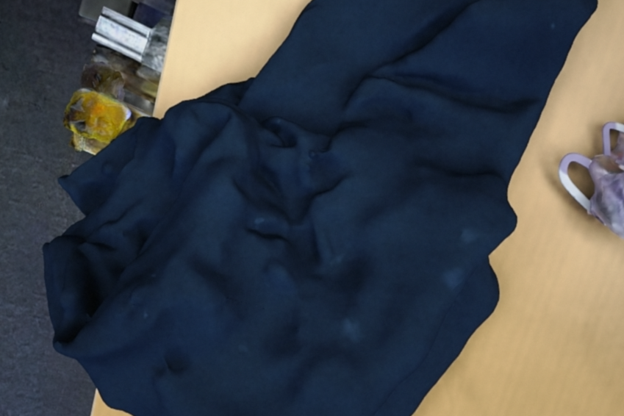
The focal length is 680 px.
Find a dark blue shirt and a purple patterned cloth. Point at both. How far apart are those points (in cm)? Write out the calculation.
Dark blue shirt: pixel (289, 193), depth ≈ 29.9 cm
Purple patterned cloth: pixel (619, 206), depth ≈ 32.4 cm
Difference in the image plane ≈ 15.8 cm
Depth difference = 32.4 − 29.9 = 2.5 cm
Total distance = √(difference in the image plane² + depth difference²) = √(15.8² + 2.5²) = 16.0 cm
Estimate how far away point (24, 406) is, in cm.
118.2
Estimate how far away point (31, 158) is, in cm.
108.6
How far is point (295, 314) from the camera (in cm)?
27.9
